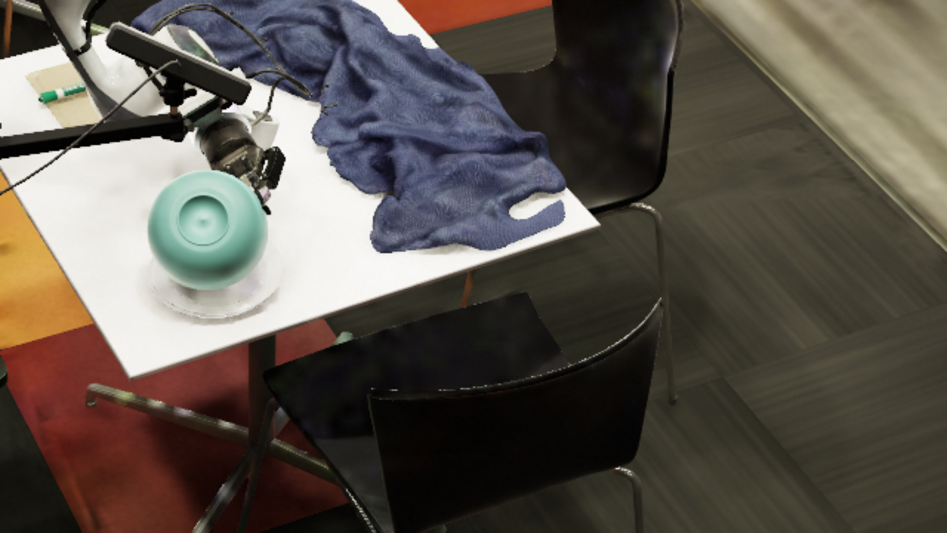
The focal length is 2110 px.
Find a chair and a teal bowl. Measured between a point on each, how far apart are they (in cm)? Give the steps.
Chair: at (394, 438), depth ≈ 284.2 cm
Teal bowl: at (188, 213), depth ≈ 288.3 cm
Gap in the image plane ≈ 41.5 cm
Depth gap = 288.3 − 284.2 = 4.1 cm
Straight-line distance = √(gap in the image plane² + depth gap²) = √(41.5² + 4.1²) = 41.7 cm
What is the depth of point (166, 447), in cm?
374.3
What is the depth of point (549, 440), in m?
2.965
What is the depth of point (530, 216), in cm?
315.2
